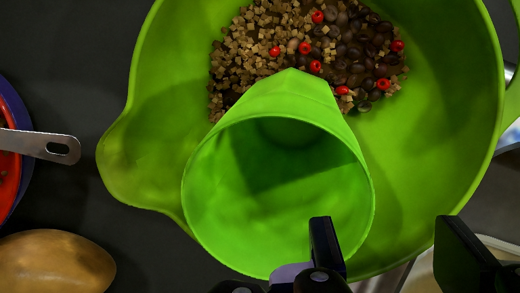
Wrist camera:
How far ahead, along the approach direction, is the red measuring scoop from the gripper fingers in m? 0.135
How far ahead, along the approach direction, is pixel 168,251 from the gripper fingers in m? 0.190
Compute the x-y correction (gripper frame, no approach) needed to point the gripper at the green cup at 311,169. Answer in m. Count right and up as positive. -0.012, -0.020
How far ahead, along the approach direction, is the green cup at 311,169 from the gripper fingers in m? 0.143
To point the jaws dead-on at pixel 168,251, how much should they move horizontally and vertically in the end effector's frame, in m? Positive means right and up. -0.113, -0.098
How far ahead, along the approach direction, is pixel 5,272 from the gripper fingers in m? 0.127
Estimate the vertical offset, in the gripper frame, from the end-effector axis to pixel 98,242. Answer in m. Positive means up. -0.092
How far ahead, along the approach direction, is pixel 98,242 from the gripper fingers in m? 0.190
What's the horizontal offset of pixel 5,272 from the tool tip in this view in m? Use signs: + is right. -0.200
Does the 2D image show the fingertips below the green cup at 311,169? yes
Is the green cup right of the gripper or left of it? left
